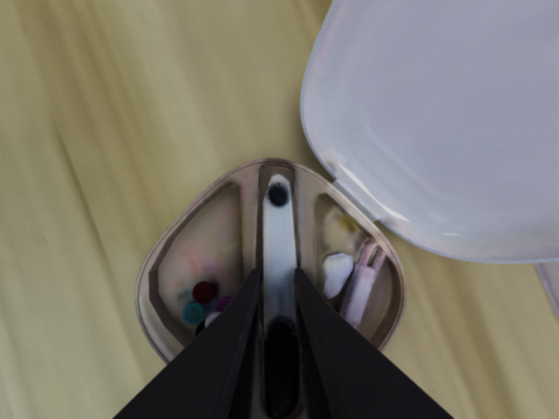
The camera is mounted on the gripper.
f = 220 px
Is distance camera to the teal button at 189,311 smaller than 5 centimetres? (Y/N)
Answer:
N
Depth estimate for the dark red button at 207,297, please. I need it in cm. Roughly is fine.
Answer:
I'd say 11 centimetres.
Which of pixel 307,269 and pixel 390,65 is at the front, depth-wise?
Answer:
Pixel 390,65 sits closer.
